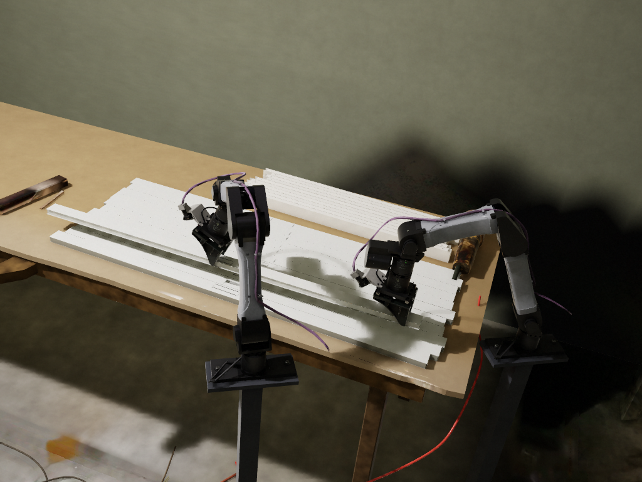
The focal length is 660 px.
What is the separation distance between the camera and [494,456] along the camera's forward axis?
204.9 centimetres

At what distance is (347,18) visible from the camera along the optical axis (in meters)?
2.840

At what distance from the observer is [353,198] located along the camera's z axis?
2.396 m

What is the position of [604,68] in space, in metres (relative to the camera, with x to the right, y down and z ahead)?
(1.103, -0.671, 2.572)

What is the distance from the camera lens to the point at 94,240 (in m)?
2.057

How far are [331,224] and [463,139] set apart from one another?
94.6cm

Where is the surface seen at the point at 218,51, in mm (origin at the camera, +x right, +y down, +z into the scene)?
(-486, -897, 3139)

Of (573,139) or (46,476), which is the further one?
(573,139)

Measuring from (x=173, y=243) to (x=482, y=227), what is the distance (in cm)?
91.0

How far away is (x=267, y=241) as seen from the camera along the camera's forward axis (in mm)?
2144

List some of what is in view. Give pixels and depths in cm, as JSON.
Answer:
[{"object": "white slat", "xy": [96, 250], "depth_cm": 201.3}, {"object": "white profile", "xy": [277, 193], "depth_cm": 237.5}, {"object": "angle grinder", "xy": [470, 243], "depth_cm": 216.7}]

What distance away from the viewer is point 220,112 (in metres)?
3.298

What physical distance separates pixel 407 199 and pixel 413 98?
492mm

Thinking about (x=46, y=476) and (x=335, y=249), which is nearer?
(x=335, y=249)

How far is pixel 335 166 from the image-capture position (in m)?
3.210

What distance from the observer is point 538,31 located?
2.593m

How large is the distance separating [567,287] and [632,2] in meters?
1.267
